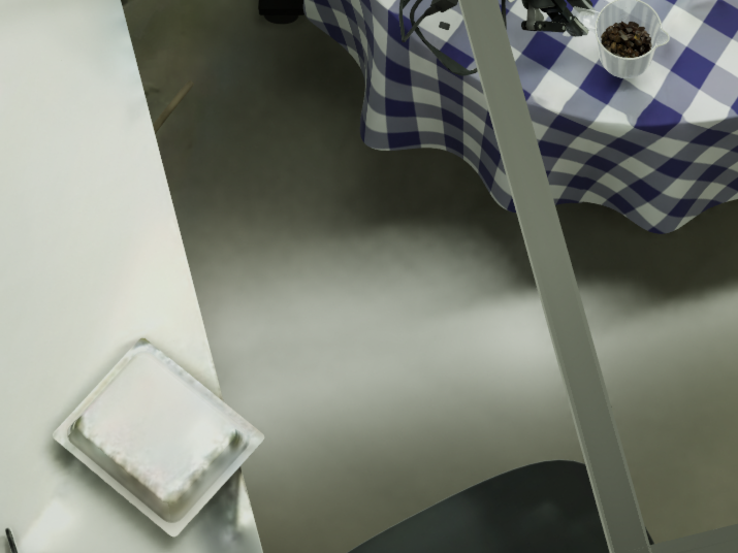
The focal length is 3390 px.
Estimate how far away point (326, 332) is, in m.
4.984
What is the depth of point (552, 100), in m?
4.334
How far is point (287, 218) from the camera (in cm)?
505.7
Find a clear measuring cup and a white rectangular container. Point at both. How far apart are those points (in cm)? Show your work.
Clear measuring cup: at (620, 11), depth ≈ 426.8 cm
White rectangular container: at (143, 404), depth ≈ 407.7 cm
Difference in the image plane ≈ 75.0 cm
Depth difference = 426.8 - 407.7 = 19.1 cm
Straight-line distance = √(difference in the image plane² + depth difference²) = √(75.0² + 19.1²) = 77.4 cm
